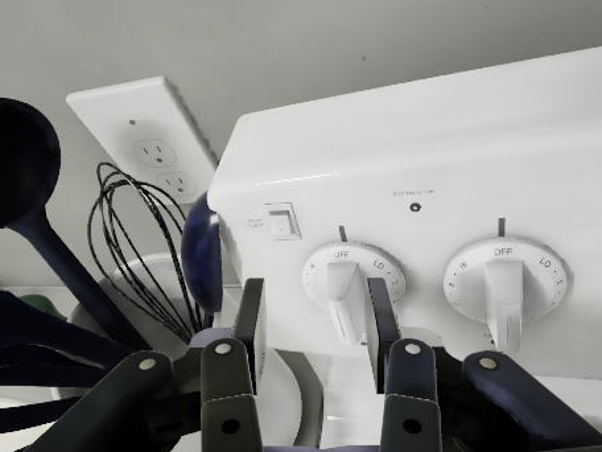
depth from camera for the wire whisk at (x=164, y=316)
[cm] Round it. I'd say 30 centimetres.
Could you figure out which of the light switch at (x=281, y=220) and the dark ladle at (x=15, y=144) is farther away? The dark ladle is further away.
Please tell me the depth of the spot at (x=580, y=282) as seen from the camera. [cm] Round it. Depth: 21 centimetres.
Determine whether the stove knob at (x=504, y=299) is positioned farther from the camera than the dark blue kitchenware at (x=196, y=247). No.
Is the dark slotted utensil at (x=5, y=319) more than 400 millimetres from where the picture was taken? No.
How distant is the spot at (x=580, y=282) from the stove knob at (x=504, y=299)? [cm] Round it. roughly 5 centimetres
